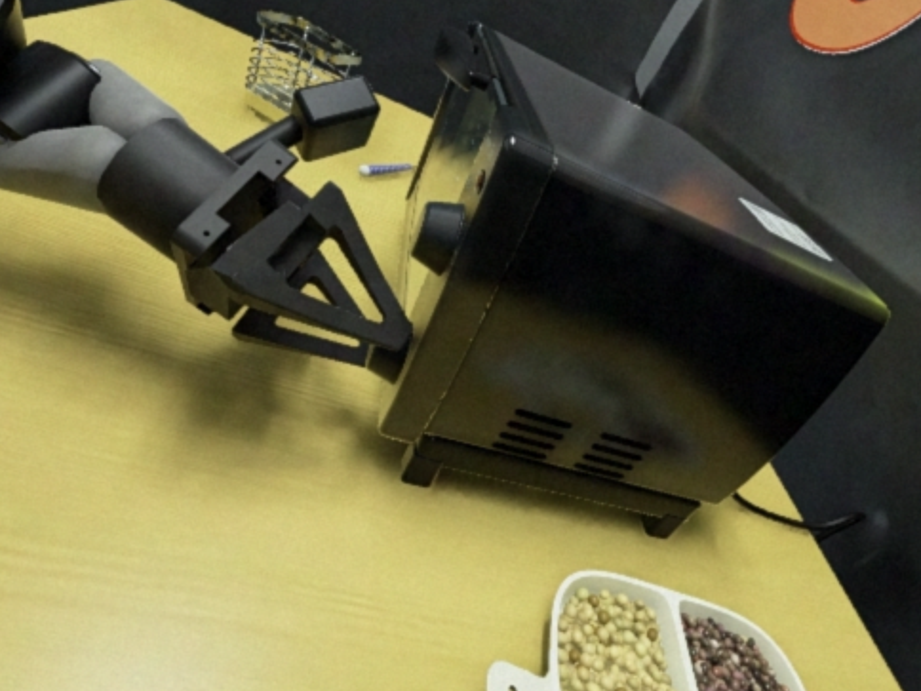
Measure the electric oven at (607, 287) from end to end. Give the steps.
True size ≈ 25.3 cm
Opposite edges: (401, 243), (869, 344)
Size in pixels = √((869 − 401)² + (344 − 243)²) = 479 px
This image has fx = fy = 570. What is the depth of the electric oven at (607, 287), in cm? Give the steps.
Depth = focal length × true size / size in pixels = 570 × 25.3 / 479 = 30.1 cm
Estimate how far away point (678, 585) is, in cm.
36.7
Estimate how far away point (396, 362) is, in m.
0.299
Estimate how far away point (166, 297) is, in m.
0.367
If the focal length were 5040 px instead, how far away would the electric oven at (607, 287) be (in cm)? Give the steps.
Depth = focal length × true size / size in pixels = 5040 × 25.3 / 479 = 266.2 cm
